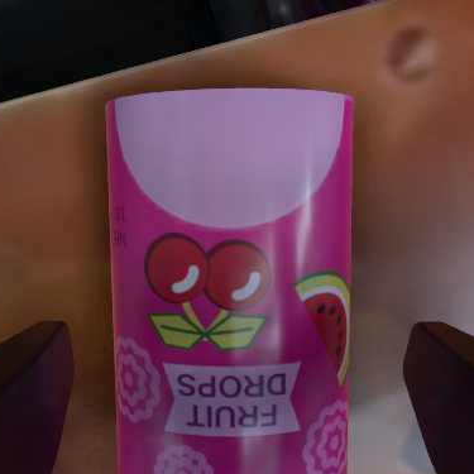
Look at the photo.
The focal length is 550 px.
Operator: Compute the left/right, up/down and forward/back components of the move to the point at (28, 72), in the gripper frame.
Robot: The gripper should go 11.4 cm to the left, 2.8 cm down and 28.2 cm forward.
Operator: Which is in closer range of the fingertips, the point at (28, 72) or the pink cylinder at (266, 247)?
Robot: Should be the pink cylinder at (266, 247).
